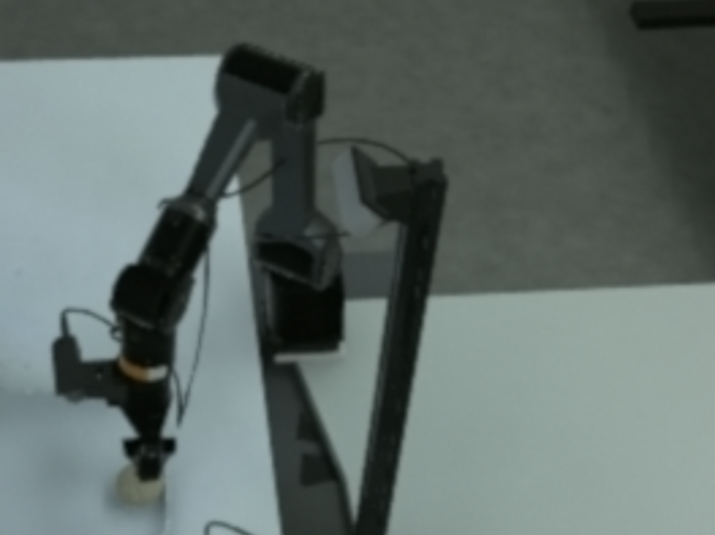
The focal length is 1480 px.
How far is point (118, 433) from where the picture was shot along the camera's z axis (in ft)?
5.514

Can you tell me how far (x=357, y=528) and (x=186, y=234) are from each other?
0.392 metres

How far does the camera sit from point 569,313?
1.928m

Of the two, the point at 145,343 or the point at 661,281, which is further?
the point at 661,281

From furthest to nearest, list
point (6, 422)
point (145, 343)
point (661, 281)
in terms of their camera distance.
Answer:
point (661, 281)
point (6, 422)
point (145, 343)

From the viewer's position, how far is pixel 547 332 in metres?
1.901

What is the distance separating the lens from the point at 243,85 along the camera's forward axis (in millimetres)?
1488

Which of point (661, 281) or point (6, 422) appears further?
point (661, 281)

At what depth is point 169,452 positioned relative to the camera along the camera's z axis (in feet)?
4.952

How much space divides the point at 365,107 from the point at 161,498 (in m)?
1.837

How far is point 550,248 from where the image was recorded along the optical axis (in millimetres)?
3054

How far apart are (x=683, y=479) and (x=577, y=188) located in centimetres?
150.1

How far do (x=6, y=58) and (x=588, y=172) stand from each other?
4.329 feet

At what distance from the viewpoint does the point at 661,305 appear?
1953 mm

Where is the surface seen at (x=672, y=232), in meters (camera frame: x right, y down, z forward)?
(0.655, -0.072, 3.119)

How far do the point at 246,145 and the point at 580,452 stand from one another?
0.589 meters

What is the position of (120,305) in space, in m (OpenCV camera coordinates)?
(-0.230, 0.037, 1.430)

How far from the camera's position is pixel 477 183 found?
3177mm

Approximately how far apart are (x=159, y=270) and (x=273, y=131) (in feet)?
0.610

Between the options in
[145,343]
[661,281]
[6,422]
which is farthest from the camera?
[661,281]

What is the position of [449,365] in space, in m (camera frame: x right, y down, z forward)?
(0.115, 0.123, 1.848)

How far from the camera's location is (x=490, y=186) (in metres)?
3.174
